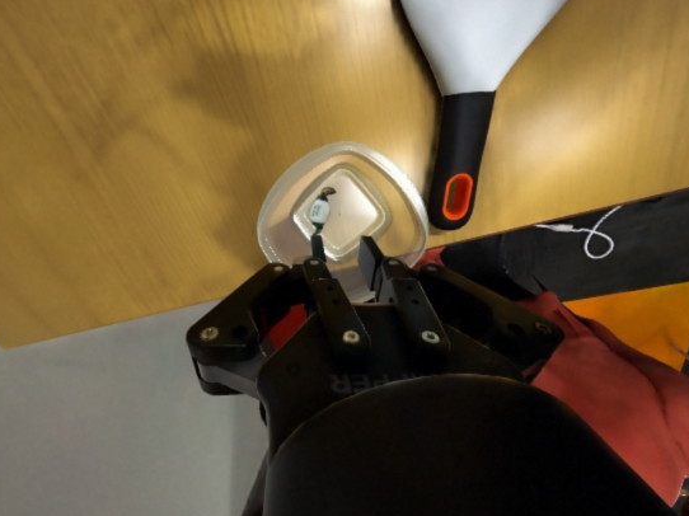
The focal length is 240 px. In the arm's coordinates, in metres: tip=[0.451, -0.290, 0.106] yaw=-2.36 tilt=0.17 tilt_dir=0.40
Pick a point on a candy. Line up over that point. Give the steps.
Candy: pixel (318, 215)
Going straight down, the gripper lands at: (339, 217)
Gap right in the picture: about -0.021 m
Gap up in the picture: about 0.005 m
Picture right, in the arm's axes = (cos(yaw), sin(yaw)) = (cos(-2.36), sin(-2.36)) = (-0.710, -0.704)
Picture up, in the arm's axes = (-sin(yaw), cos(yaw)) = (0.704, -0.710)
Move = gap right * picture right + gap up * picture up = -0.021 * (-0.710, -0.704) + 0.005 * (0.704, -0.710) = (0.018, 0.011) m
New position = tip + move = (0.451, -0.290) + (0.018, 0.011) = (0.469, -0.279) m
Length of the move = sqrt(0.018^2 + 0.011^2) = 0.021 m
Lined up to begin with (within 0.02 m)? 0.021 >= 0.02, so no
